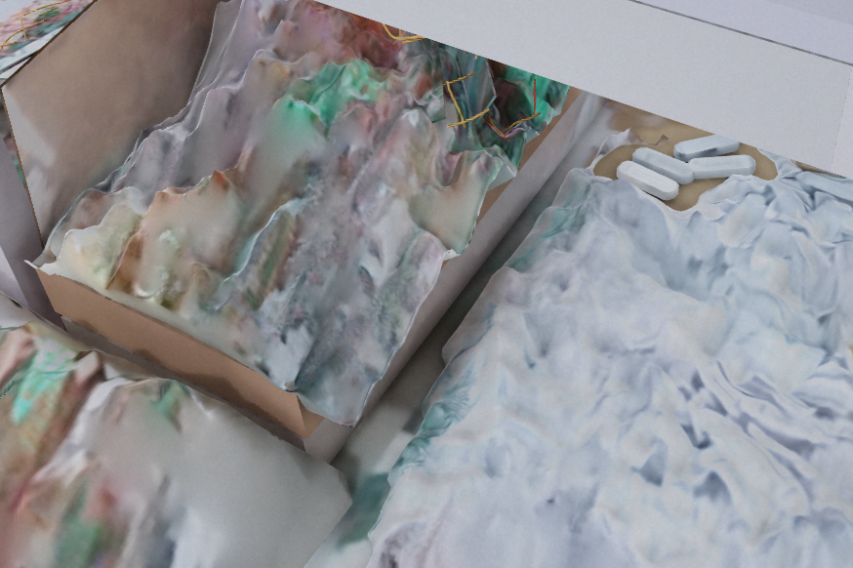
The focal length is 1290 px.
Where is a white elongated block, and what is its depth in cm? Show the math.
Position in the image: (702, 171)
Endpoints: (692, 168), (755, 164)
Span in pixels = sqrt((755 - 692)^2 + (168 - 164)^2) = 63 px
Real span: about 5.3 cm
Depth = focal length * real span / span in pixels = 1290 * 5.3 / 63 = 108.5 cm
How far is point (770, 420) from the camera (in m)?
0.902
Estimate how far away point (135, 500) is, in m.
0.871
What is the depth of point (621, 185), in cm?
104.4
